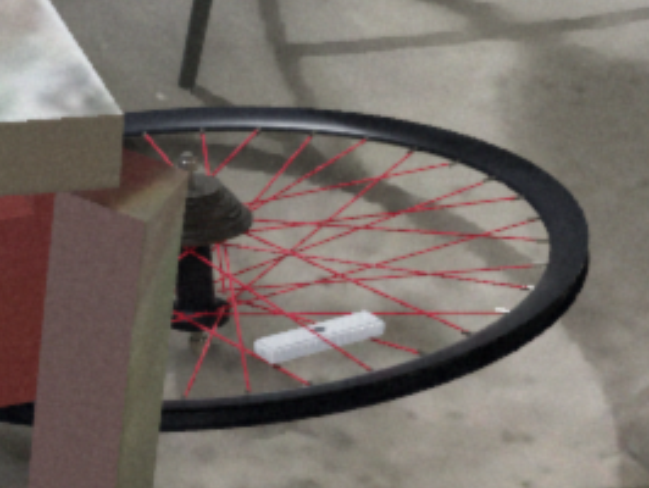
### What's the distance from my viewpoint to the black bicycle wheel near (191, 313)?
3.12m

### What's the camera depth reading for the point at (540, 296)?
3.00m

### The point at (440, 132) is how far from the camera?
3.32m

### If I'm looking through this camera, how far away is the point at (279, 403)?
2.86m

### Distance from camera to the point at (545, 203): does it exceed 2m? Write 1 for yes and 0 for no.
1

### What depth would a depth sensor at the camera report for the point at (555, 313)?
3.01m

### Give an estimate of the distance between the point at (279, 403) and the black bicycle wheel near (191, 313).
0.28m

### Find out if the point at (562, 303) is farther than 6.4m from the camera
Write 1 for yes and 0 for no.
0

